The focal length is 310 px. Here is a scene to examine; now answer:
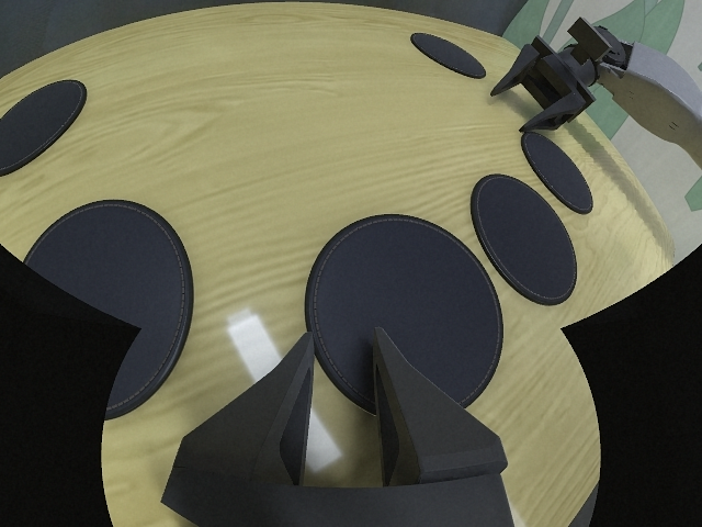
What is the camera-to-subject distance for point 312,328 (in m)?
0.133

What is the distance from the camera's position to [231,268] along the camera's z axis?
0.455 ft

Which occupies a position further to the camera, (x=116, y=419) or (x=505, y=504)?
(x=116, y=419)

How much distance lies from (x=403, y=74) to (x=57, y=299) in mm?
328

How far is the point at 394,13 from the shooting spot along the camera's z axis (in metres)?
0.375

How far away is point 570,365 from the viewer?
169mm

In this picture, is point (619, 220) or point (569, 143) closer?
point (619, 220)

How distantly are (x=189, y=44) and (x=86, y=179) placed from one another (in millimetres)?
177

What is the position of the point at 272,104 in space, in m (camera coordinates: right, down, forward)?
(-0.056, -0.113, 0.196)

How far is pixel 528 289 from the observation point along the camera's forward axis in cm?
18.0

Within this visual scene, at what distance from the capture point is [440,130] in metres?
0.236

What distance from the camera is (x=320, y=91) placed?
0.217 m

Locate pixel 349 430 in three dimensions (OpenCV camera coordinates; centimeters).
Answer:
(-0.1, 7.3, 12.1)

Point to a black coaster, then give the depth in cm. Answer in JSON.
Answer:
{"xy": [534, 149], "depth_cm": 27.0}

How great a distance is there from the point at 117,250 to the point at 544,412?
253mm

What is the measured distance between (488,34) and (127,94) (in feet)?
2.240

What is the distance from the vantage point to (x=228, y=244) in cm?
14.3

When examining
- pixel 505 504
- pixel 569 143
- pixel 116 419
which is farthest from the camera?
pixel 569 143
